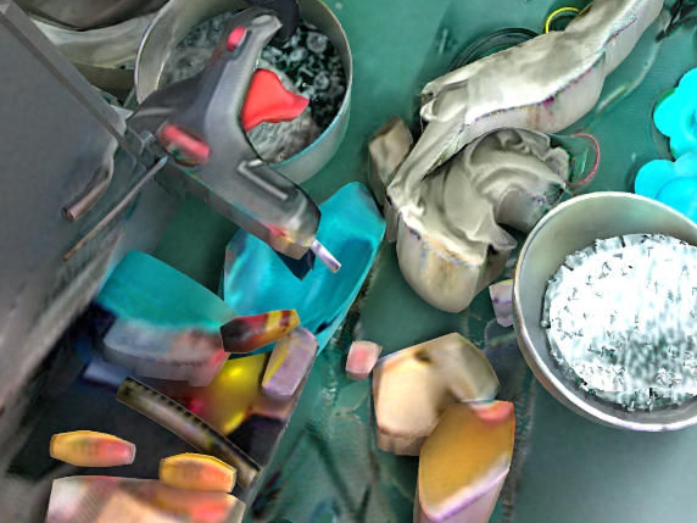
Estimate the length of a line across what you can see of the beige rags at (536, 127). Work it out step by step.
Actual size ≈ 11.1 cm
Edge pixels: (461, 67), (584, 166)
Size in the image = √((584 − 461)² + (166 − 67)²) = 158 px
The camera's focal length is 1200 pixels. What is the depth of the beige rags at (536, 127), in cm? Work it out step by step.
Distance = focal length × actual size / size in the image = 1200 × 11.1 / 158 = 84.3 cm
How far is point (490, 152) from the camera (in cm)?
81.8
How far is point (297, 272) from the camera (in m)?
0.771
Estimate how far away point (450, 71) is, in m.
0.866
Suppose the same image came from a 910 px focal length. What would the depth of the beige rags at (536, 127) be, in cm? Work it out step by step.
Distance = focal length × actual size / size in the image = 910 × 11.1 / 158 = 63.9 cm
